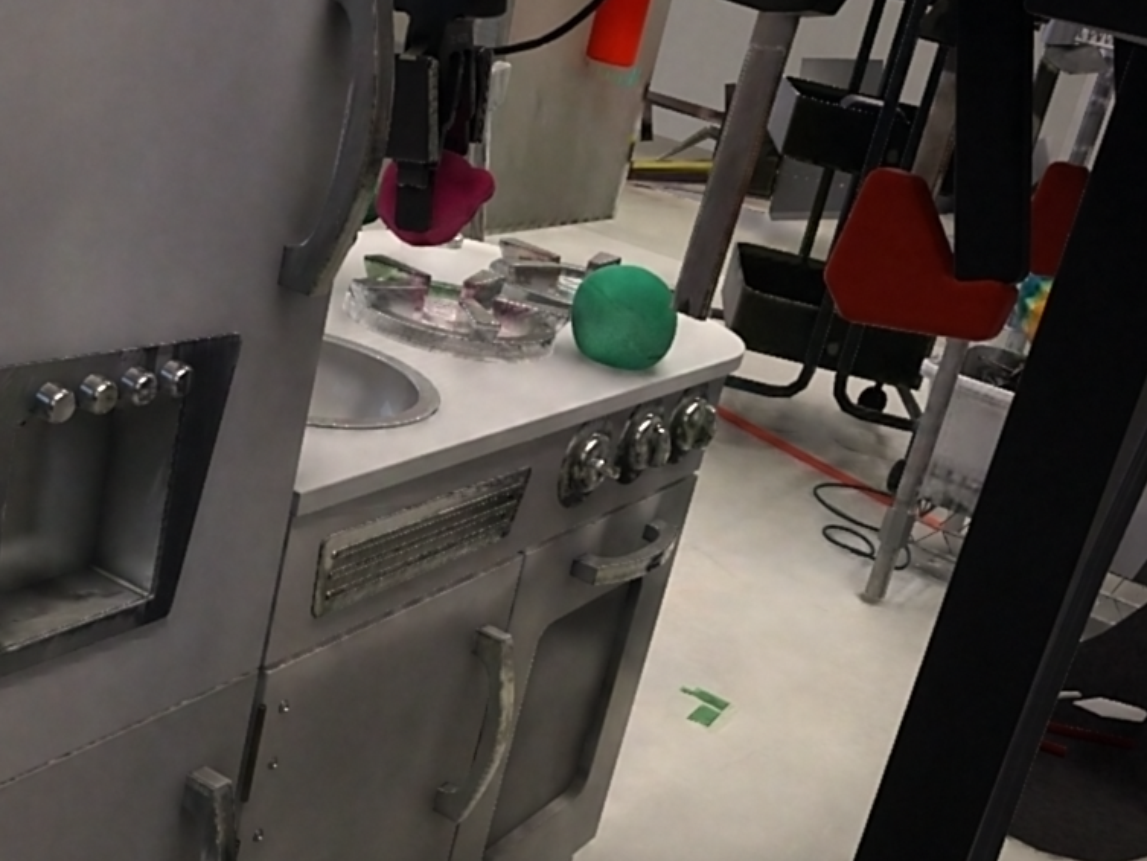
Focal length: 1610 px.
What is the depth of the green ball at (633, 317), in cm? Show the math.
Actual size ≈ 6.5 cm
Endpoints: (571, 317), (677, 317)
Size in pixels = 677 - 571 = 106 px
Distance = focal length * actual size / size in pixels = 1610 * 6.5 / 106 = 98.7 cm
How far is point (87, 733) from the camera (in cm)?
61.9
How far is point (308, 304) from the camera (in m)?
0.64
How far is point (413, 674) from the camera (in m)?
0.85
